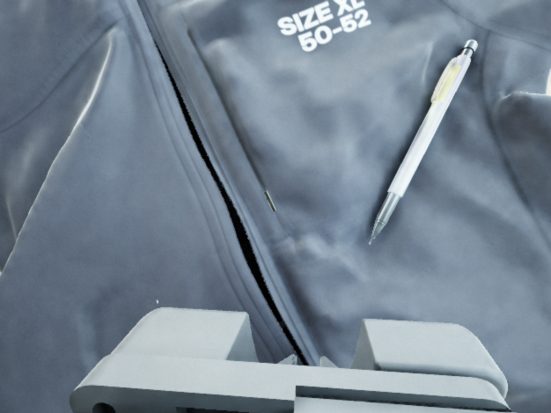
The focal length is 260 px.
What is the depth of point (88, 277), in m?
0.157
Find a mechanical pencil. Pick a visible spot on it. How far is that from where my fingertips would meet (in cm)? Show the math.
Where the fingertips would meet: at (307, 362), depth ≈ 14.5 cm
Mechanical pencil: at (406, 171), depth ≈ 16.1 cm
Forward = object depth − fingertip depth = 16.1 − 14.5 = 1.6 cm
Right of the fingertips ≈ 6.1 cm
Down from the fingertips ≈ -10.9 cm
Total distance = √(forward² + right² + down²) = √(1.6² + 6.1² + (-10.9)²) = 12.6 cm
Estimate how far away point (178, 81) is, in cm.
17.8
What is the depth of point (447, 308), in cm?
15.2
